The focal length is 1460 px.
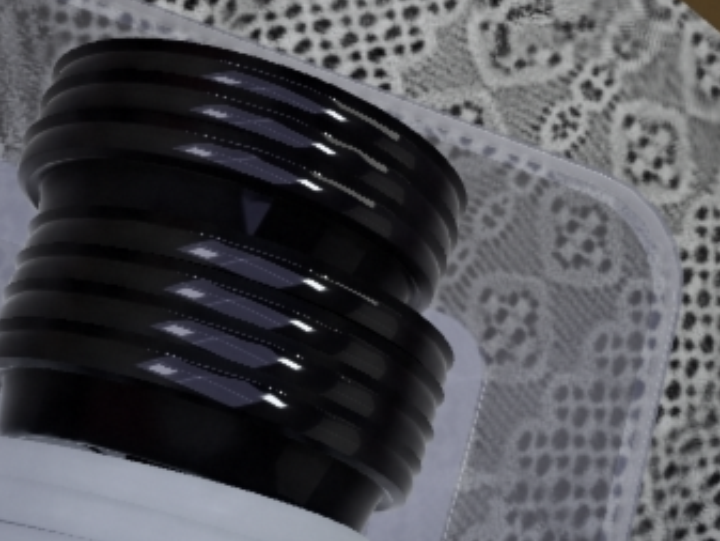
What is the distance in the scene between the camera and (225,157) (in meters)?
0.240

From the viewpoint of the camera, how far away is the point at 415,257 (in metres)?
0.258

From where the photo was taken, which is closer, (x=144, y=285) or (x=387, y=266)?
(x=144, y=285)

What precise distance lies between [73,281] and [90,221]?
0.012 m

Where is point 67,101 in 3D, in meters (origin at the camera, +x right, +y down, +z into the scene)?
(-0.051, -0.029, 0.257)

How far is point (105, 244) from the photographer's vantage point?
0.794 feet

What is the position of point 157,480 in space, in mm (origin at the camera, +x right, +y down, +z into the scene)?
(-31, 32, 224)

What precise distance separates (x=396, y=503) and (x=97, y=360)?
64mm

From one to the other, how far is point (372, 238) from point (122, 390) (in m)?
0.050

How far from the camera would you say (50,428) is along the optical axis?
24.0 cm

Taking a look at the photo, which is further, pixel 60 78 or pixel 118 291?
pixel 60 78

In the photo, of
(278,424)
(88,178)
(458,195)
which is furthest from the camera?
(458,195)

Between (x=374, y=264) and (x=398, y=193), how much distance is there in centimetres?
1.4

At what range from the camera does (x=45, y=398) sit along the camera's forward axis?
0.242 m

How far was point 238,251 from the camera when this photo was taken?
237mm

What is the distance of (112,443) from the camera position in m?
0.235

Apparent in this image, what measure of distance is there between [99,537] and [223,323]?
1.51 inches

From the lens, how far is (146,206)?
0.245m

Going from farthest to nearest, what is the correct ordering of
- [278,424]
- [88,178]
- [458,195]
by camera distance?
[458,195] → [88,178] → [278,424]

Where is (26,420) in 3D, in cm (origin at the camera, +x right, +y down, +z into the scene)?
(-5.5, 2.5, 24.4)

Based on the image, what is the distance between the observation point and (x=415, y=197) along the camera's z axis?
0.256 m
